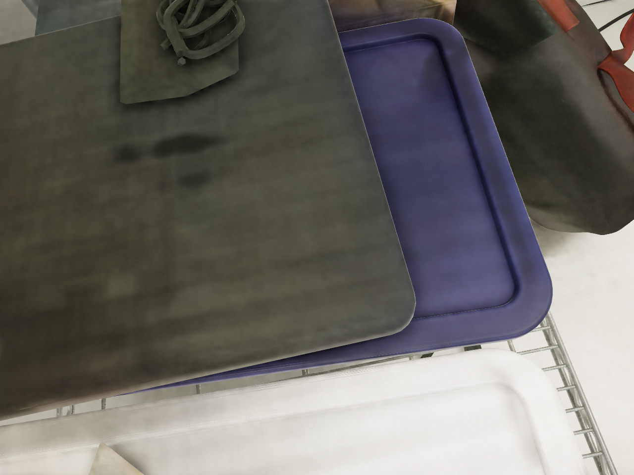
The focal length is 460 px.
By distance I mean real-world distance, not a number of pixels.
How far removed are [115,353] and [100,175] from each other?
0.460 feet

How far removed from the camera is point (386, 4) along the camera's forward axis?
18.23 inches

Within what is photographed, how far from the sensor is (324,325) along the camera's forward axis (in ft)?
0.899

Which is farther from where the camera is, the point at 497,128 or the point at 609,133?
the point at 497,128

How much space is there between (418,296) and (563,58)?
31.8cm

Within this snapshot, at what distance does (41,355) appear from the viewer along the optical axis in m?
0.287

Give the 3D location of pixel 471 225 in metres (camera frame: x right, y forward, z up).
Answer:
(0.110, 0.325, 0.008)

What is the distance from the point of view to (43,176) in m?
0.352

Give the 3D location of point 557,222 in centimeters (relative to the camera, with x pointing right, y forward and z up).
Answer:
(30.8, 58.2, 1.9)

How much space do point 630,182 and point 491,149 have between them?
0.247 metres

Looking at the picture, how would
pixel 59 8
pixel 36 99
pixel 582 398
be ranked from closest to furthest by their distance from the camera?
pixel 36 99, pixel 582 398, pixel 59 8

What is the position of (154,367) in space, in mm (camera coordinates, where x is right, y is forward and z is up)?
(-98, 275, -79)

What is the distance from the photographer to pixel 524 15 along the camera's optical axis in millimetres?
446

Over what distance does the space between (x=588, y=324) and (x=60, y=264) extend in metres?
0.617

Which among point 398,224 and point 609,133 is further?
point 609,133

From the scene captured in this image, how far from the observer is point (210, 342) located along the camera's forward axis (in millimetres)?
278

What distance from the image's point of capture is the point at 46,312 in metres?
0.300

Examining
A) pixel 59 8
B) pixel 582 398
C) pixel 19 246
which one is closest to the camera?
pixel 19 246

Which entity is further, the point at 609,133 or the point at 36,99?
the point at 609,133

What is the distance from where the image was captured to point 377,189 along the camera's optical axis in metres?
0.312

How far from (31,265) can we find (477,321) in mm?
304

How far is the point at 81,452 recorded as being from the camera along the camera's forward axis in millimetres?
298

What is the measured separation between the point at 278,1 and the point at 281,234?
0.235m
